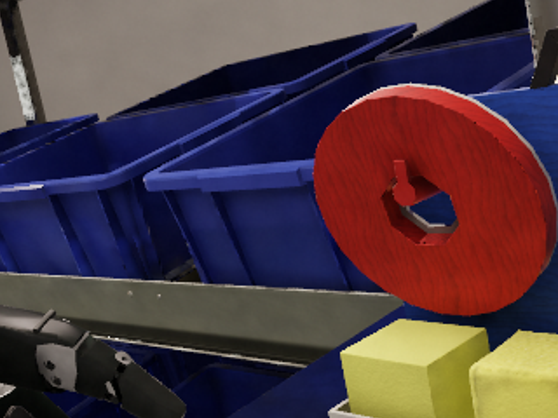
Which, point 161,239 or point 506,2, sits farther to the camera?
point 506,2

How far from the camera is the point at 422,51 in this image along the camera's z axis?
4.144ft

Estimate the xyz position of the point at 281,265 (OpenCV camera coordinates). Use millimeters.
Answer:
(2, 60, 923)

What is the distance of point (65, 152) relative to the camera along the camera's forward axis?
1.538m

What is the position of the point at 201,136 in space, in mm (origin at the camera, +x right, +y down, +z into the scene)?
(-105, -97, 1159)

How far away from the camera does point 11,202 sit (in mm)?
1228

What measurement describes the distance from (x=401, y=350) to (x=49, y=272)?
87.1cm

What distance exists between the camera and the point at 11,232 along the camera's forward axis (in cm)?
127.2

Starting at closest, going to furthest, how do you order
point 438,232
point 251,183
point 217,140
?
point 438,232 < point 251,183 < point 217,140

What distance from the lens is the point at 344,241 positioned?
550mm

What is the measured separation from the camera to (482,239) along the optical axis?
487 millimetres

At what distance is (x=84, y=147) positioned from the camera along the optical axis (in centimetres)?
157.1

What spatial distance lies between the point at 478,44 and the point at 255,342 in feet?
1.616

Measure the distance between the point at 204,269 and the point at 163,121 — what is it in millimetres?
541

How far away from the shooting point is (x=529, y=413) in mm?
442

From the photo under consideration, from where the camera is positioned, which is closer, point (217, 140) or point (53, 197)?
point (217, 140)

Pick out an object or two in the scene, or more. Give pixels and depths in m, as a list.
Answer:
- red disc (450, 277): 0.514 m

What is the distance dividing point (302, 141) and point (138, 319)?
32.1 centimetres
